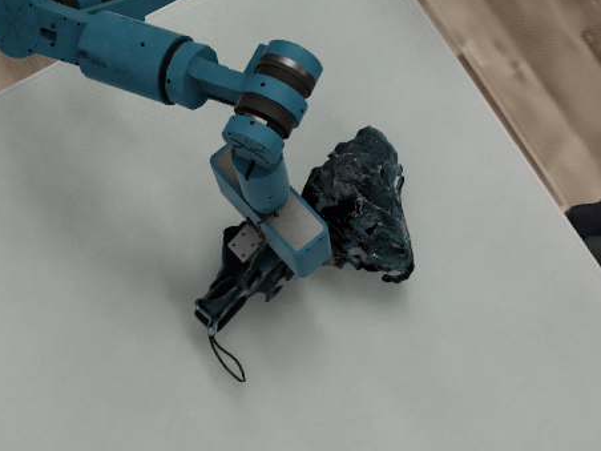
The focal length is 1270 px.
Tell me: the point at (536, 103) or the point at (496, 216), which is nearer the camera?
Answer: The point at (496, 216).
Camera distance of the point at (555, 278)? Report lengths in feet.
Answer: 4.8 ft.
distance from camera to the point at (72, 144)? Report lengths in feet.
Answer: 5.1 ft.
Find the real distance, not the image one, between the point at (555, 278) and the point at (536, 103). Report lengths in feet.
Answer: 3.2 ft.
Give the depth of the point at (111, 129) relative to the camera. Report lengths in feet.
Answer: 5.1 ft.
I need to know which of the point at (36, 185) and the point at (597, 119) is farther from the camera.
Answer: The point at (597, 119).
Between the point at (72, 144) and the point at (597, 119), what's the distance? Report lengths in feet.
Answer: 3.8 ft.
